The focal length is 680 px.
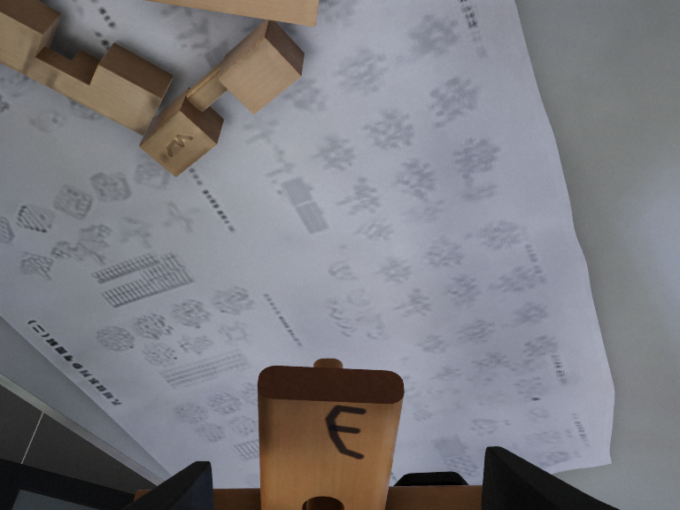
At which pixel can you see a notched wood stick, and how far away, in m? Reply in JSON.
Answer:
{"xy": [297, 459], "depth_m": 0.136}

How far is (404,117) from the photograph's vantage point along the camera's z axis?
27.7 cm

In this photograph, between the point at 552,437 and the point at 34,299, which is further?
the point at 552,437

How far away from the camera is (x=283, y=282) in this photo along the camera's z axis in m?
0.339

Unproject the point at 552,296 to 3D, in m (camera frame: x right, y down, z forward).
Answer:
(0.107, 0.021, 0.342)

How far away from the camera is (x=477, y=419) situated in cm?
41.1

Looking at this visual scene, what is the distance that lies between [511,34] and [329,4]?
69mm

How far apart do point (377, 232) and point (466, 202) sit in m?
0.043

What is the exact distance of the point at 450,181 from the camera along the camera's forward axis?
298 mm

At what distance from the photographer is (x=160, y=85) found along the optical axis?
10.07 inches

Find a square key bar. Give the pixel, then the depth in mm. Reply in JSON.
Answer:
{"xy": [272, 57], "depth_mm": 240}

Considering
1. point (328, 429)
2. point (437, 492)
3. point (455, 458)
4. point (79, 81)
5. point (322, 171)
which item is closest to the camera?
point (328, 429)

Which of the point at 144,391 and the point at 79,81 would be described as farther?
the point at 144,391

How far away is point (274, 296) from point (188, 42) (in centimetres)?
13.7

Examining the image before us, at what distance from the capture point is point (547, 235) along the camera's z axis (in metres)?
0.317

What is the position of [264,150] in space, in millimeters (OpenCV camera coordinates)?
(-32, -45, 289)

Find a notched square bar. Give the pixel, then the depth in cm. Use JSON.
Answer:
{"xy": [119, 73], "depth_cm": 24.6}

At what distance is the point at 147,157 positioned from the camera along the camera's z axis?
292 mm

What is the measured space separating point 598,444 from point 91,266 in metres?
0.322

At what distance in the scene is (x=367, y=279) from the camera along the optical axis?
0.337 m
